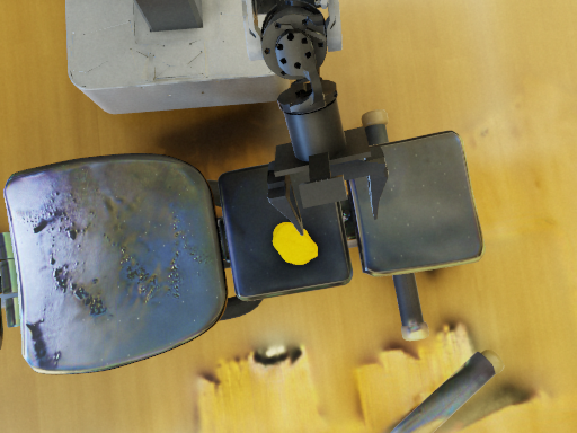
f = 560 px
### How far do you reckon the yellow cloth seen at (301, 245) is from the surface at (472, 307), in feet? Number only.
2

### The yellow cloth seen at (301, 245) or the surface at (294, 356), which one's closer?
yellow cloth seen at (301, 245)

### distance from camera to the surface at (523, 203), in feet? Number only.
5

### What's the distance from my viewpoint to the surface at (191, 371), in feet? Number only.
5

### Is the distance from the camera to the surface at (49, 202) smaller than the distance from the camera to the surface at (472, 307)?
yes

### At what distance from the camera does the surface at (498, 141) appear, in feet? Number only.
5

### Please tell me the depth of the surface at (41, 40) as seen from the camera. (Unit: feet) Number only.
5

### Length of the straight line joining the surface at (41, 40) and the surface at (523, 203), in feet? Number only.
4

